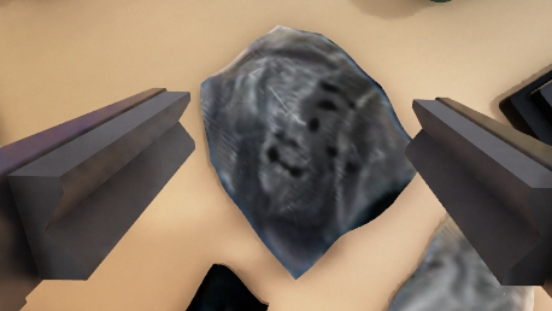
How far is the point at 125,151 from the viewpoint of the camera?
7.4cm

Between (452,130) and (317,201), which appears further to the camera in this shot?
(317,201)

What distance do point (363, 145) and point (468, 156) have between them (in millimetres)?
79

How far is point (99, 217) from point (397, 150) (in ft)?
0.401

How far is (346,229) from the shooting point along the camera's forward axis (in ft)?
0.497

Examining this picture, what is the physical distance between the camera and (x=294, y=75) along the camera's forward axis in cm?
15.4

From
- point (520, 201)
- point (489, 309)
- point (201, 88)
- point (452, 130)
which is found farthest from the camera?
point (201, 88)

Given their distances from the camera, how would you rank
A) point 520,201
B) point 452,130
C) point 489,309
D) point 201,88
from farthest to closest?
point 201,88
point 489,309
point 452,130
point 520,201

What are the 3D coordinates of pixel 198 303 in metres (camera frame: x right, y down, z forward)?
(-0.033, 0.063, 0.151)

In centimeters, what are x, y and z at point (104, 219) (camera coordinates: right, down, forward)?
(-3.2, 1.2, 6.8)

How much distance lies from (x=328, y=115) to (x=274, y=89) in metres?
0.027

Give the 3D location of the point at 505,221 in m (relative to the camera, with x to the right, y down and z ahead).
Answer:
(0.043, 0.012, 0.060)

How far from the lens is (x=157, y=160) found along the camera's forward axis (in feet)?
0.302

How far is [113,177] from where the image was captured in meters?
0.076

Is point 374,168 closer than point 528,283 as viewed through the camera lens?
No

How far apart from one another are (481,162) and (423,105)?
3.8cm

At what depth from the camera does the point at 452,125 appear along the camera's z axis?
0.254 ft

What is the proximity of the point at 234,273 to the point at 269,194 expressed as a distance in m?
0.039

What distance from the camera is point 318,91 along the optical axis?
0.156 meters

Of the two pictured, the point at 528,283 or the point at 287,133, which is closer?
the point at 528,283

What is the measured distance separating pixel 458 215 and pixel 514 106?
0.396 ft

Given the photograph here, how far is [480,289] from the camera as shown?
134mm

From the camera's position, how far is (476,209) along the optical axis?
0.068 metres
